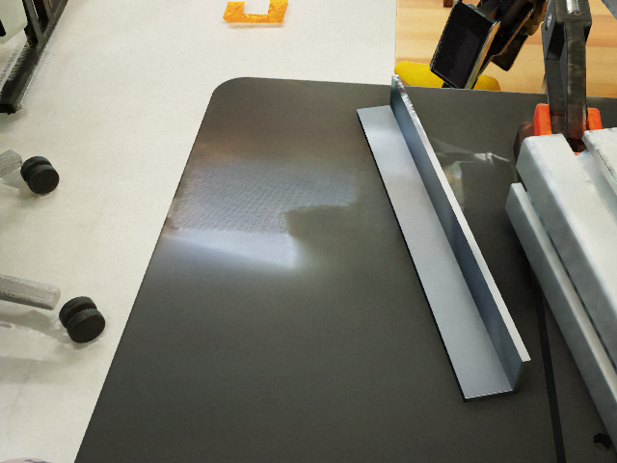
Input: depth from camera for the angle bar at pixel 438,247
Output: It's 302 mm away.
Input: depth from camera for the spot at pixel 489,66
Output: It's 690 mm away.
Input: depth from camera for the spot at pixel 255,288
Output: It's 292 mm away.
Input: depth from camera for the spot at pixel 200,453
Output: It's 244 mm away.
